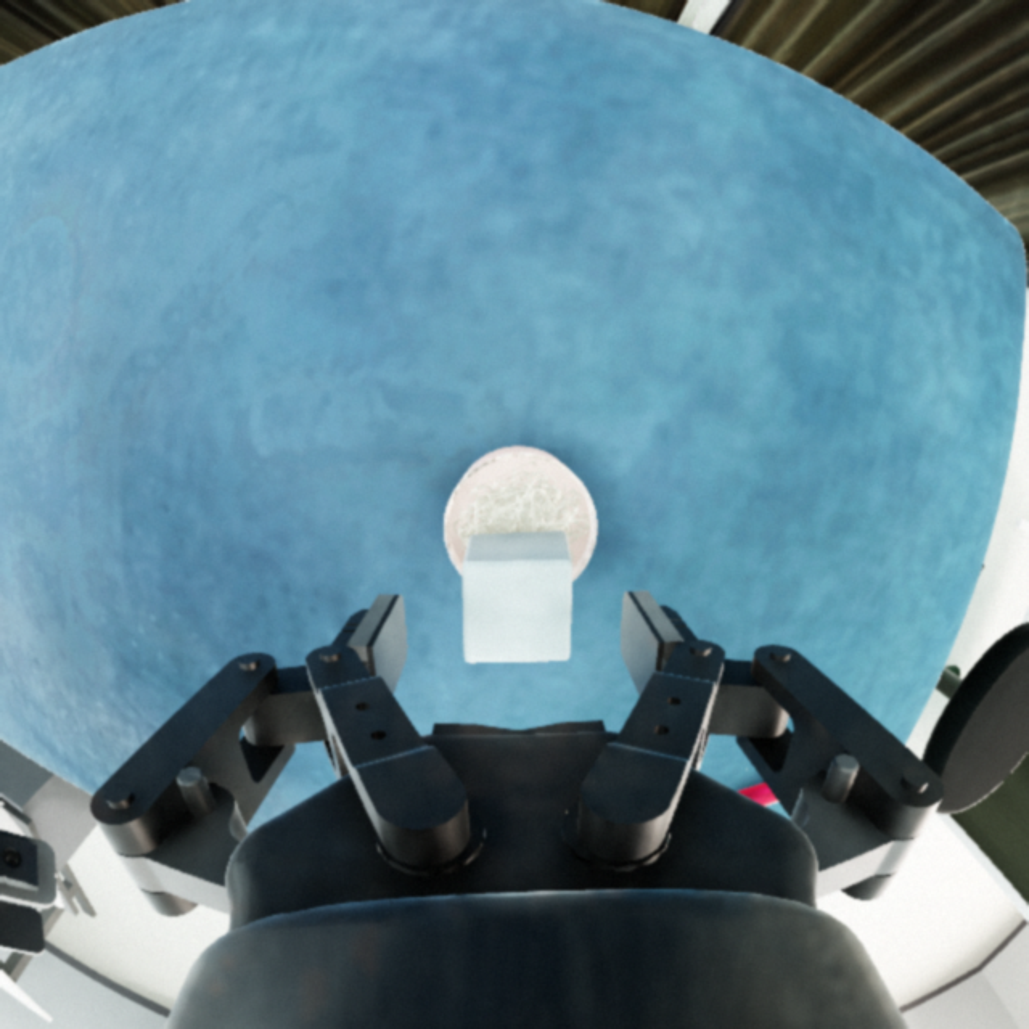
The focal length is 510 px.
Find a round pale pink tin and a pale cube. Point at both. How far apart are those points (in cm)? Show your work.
Round pale pink tin: pixel (529, 486), depth: about 19.5 cm
Pale cube: pixel (534, 589), depth: about 16.6 cm
Offset across the image: about 3.5 cm
Depth offset = 19.5 - 16.6 = 2.9 cm
Total distance = sqrt(offset across the image^2 + depth offset^2) = sqrt(3.5^2 + 2.9^2) = 4.5 cm
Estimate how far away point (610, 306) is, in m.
0.215
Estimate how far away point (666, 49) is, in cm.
18.1
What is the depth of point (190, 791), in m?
0.062
